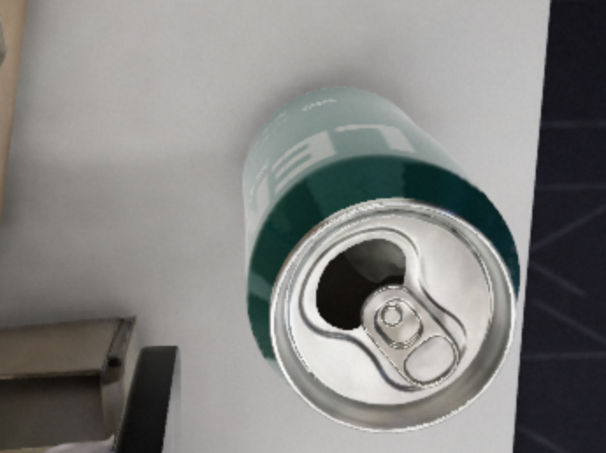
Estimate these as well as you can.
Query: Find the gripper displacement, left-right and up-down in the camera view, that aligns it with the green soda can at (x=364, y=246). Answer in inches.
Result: Left by 0.2 inches / up by 0.4 inches
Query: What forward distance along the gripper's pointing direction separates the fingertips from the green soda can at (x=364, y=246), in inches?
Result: 1.5 inches
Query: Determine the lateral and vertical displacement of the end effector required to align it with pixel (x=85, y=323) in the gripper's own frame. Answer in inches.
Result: Left by 3.5 inches / down by 2.1 inches
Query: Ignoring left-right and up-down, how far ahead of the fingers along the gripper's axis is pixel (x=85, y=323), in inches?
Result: 5.5 inches
